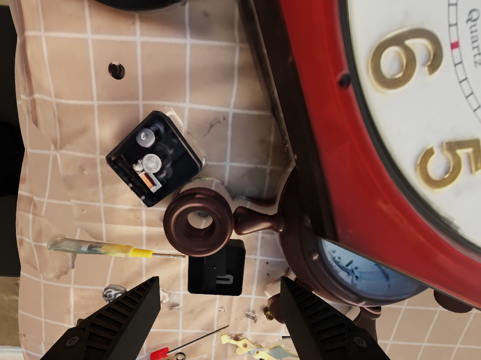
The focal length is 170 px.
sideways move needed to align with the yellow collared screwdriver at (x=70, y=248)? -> 148 mm to the left.
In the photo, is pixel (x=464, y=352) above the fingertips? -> No.
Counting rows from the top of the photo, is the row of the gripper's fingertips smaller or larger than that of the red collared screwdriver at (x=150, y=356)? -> Smaller.
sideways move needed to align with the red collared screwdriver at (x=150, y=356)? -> 82 mm to the left.
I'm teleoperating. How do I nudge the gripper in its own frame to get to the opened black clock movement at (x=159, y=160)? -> 51 mm to the left; 99 mm up; 13 mm forward.
